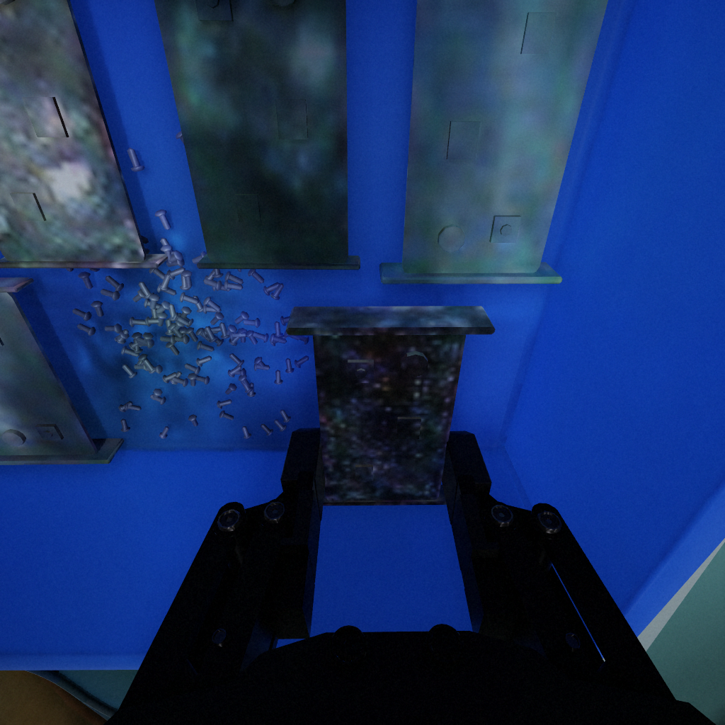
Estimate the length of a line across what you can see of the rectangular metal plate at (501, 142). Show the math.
Physical size ≈ 3.5 cm
Endpoints: (409, 130), (569, 152)
Size in pixels = √((569 − 409)² + (152 − 130)²) = 162 px
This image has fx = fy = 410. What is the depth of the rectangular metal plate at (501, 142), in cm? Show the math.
Depth = focal length × physical size / size in pixels = 410 × 3.5 / 162 = 8.9 cm
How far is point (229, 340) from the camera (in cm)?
11.9
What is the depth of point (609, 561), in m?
0.09
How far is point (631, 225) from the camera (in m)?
0.08
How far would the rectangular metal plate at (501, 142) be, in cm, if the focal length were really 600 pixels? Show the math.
Depth = focal length × physical size / size in pixels = 600 × 3.5 / 162 = 13.0 cm
